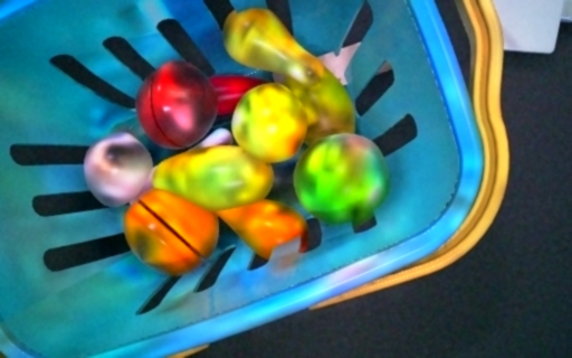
How far are the toy garlic located at (127, 166) and the toy pear located at (280, 52) from each other, in inches?
5
In this picture, how far from the camera is the toy pear located at (280, 52), in inches?
11
How much distance separates the camera from pixel (372, 253), in inches?
8
